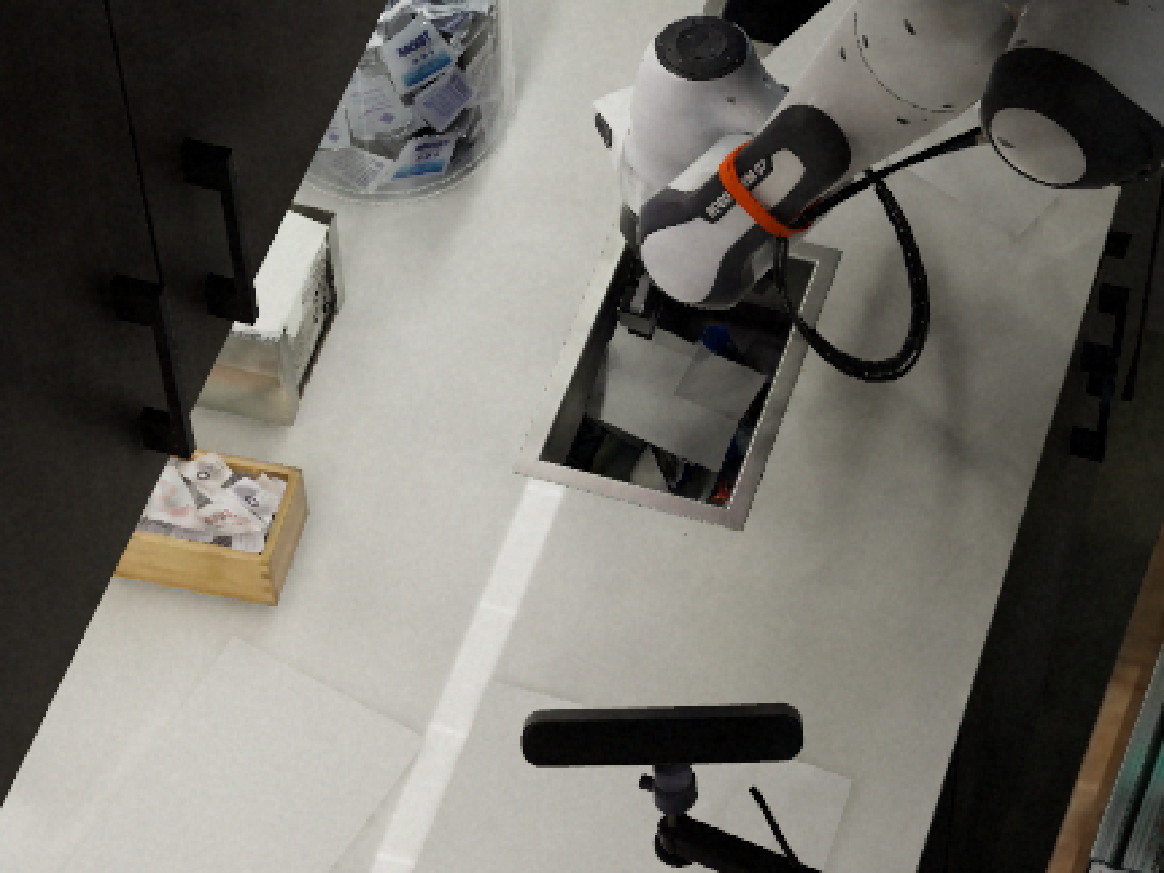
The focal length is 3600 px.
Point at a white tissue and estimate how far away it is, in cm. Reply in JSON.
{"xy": [688, 410], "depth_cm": 298.5}
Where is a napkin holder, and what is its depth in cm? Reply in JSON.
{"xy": [265, 370], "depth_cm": 281.6}
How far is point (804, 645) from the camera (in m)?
2.724
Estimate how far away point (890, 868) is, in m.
2.605
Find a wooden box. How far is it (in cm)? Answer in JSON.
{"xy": [181, 567], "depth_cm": 275.2}
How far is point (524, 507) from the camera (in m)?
2.812
